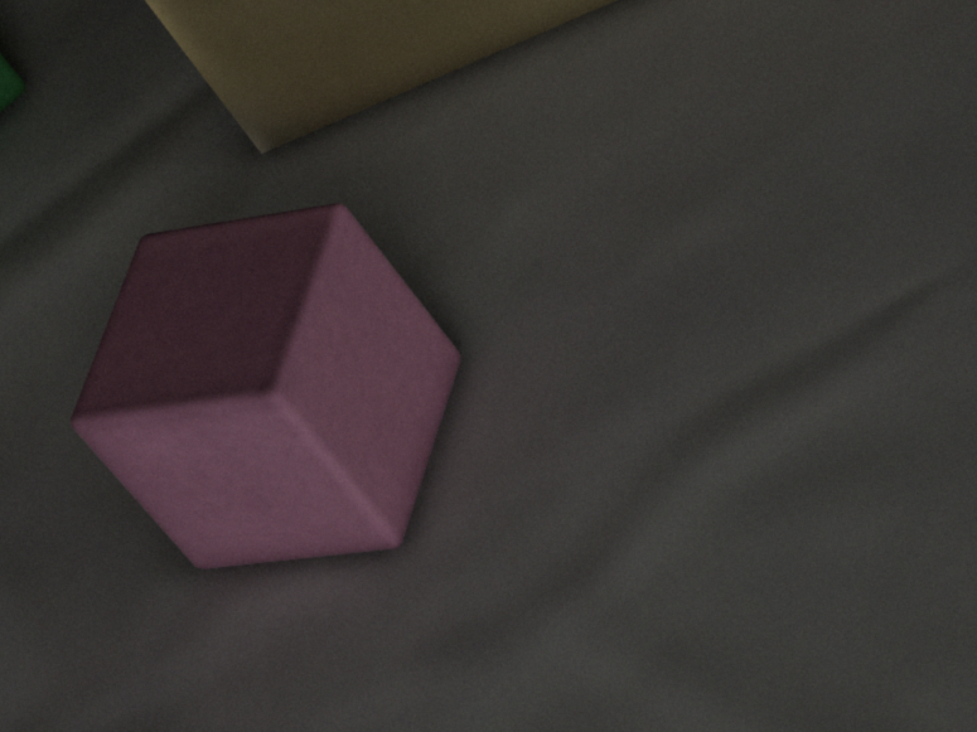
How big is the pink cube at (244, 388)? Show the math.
True size ≈ 10.0 cm
Edges: (74, 407), (458, 366)
Apparent size = √((458 − 74)² + (407 − 366)²) = 386 px
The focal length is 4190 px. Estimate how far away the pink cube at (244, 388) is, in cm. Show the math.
Depth = focal length × true size ÷ apparent size = 4190 × 10.0 ÷ 386 = 108.5 cm
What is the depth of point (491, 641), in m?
0.987
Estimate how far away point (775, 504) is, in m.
0.969
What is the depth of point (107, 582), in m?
1.073
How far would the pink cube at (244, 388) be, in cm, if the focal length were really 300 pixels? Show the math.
Depth = focal length × true size ÷ apparent size = 300 × 10.0 ÷ 386 = 7.8 cm
